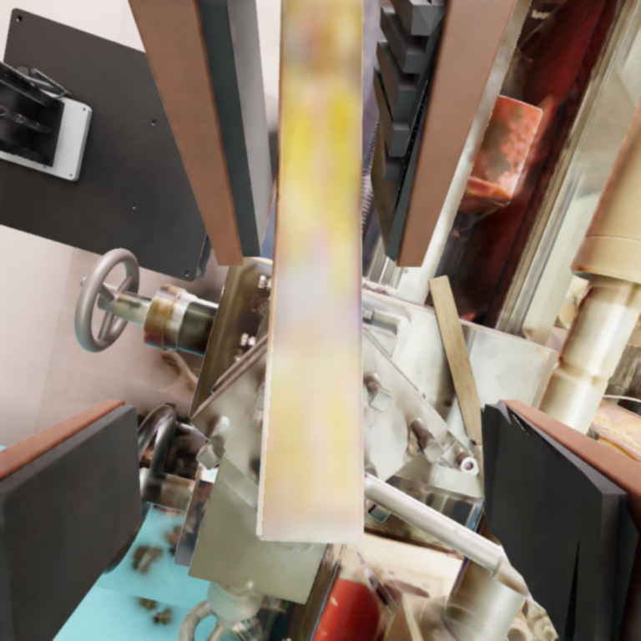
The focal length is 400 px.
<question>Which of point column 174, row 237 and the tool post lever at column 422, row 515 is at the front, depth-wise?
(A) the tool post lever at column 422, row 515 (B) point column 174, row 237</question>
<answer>(A) the tool post lever at column 422, row 515</answer>
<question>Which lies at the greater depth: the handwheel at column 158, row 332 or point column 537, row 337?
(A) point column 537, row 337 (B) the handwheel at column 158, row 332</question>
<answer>(A) point column 537, row 337</answer>
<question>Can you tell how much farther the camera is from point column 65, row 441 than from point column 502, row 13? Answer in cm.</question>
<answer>2.2 centimeters</answer>
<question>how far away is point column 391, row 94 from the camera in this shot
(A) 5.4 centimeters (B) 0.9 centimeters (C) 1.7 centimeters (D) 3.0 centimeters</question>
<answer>(A) 5.4 centimeters</answer>
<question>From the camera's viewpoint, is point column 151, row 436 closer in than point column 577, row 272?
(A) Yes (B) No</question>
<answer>(B) No</answer>
